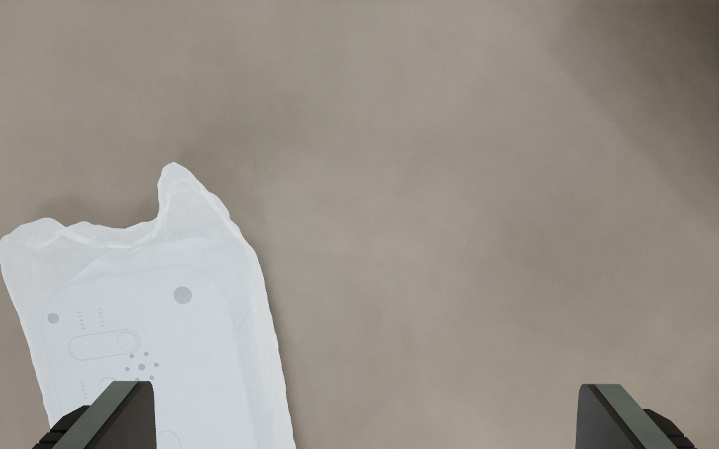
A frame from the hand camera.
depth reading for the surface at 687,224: 30.0 cm
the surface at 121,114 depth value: 28.0 cm
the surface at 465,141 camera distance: 28.9 cm
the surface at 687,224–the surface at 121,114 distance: 24.0 cm
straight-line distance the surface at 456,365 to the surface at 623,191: 10.3 cm
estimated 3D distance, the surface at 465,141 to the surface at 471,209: 2.9 cm
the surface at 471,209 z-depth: 29.5 cm
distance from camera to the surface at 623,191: 29.6 cm
